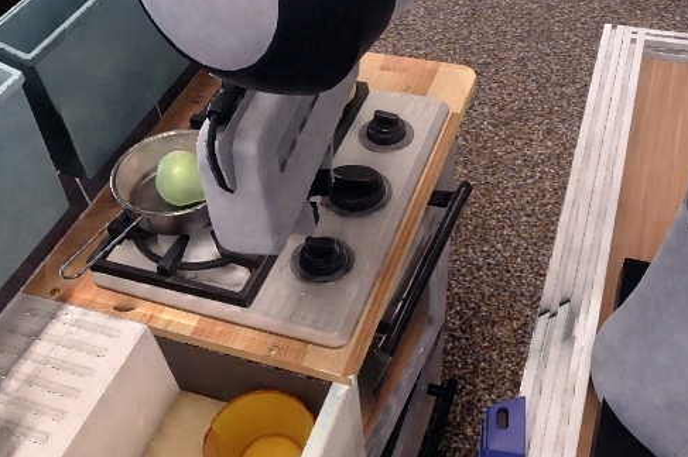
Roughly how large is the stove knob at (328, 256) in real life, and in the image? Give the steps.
Real size ~ 3.4 cm
Endpoints: (299, 256), (345, 256)
Size in the image = 345 - 299 = 46 px
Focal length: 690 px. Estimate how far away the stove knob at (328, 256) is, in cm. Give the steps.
Depth = focal length * real size / size in the image = 690 * 3.4 / 46 = 51.0 cm
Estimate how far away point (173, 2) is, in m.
0.220
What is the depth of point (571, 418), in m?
0.425
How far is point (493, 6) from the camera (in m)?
1.768
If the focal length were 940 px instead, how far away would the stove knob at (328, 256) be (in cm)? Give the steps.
Depth = focal length * real size / size in the image = 940 * 3.4 / 46 = 69.5 cm
